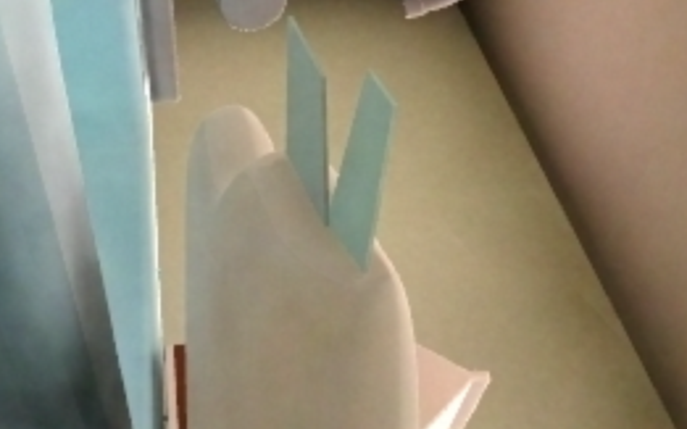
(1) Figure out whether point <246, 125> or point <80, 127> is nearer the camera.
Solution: Out of point <80, 127> and point <246, 125>, closest to the camera is point <246, 125>.
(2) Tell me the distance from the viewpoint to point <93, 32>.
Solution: In this image, the depth of point <93, 32> is roughly 10.7 inches.
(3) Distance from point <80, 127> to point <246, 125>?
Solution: The real-world distance between point <246, 125> and point <80, 127> is approximately 7.9 inches.
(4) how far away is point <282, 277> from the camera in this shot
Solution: The z-distance from the camera to point <282, 277> is 2.7 inches.
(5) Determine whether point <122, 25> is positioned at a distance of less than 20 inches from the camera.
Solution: yes
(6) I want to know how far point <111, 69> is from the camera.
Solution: The depth of point <111, 69> is 11.3 inches.
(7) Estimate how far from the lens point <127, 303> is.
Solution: The distance between the lens and point <127, 303> is 10.5 inches.
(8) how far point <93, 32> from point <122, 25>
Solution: The direct distance between point <93, 32> and point <122, 25> works out to 0.4 inches.
